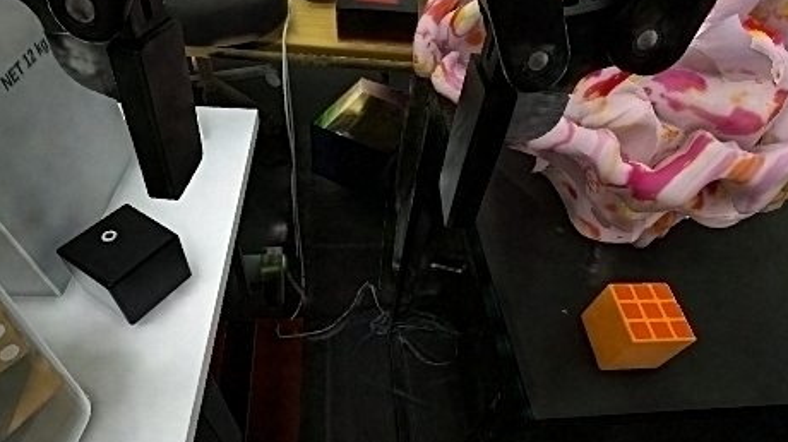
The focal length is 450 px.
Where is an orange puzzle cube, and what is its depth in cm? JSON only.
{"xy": [641, 314], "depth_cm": 35.7}
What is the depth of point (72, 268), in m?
0.41
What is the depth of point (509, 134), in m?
0.10
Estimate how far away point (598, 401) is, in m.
0.37
